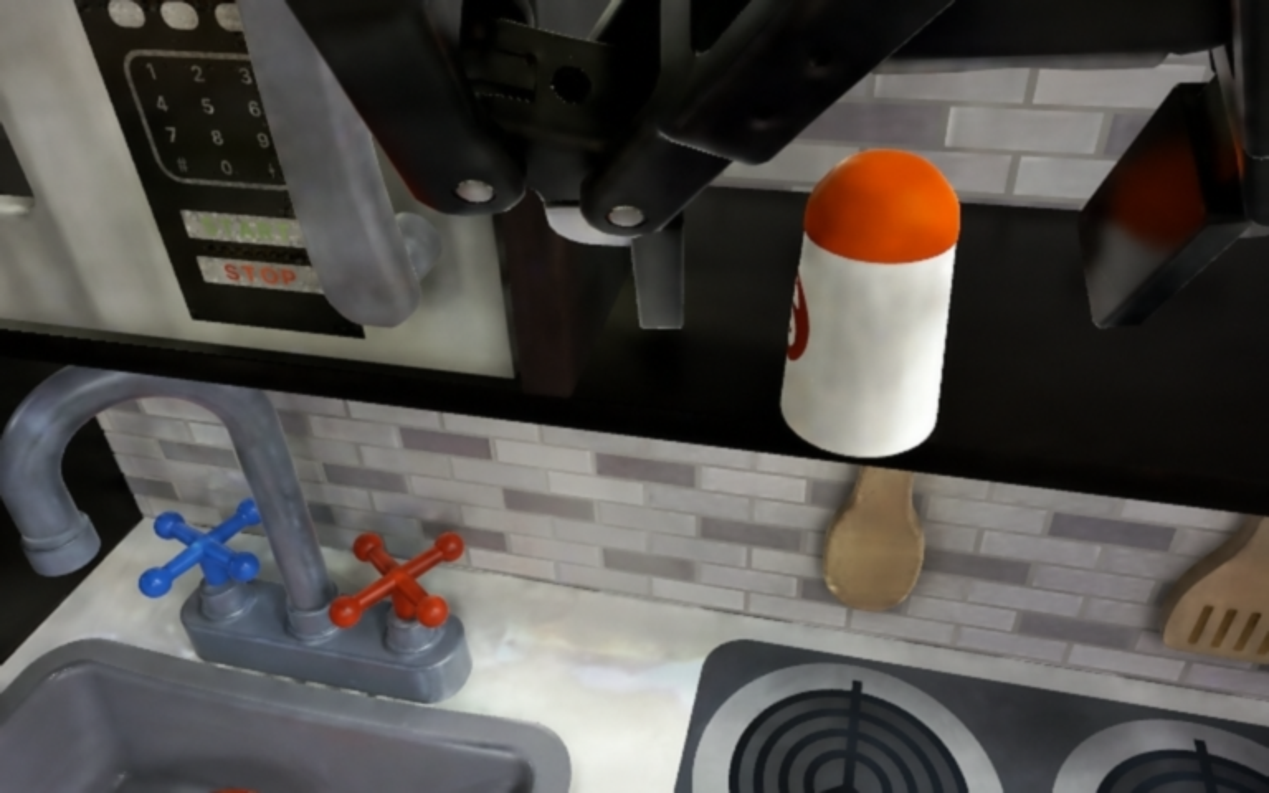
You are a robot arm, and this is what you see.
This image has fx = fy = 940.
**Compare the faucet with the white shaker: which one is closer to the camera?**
The white shaker.

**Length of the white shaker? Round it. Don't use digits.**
Six centimetres.

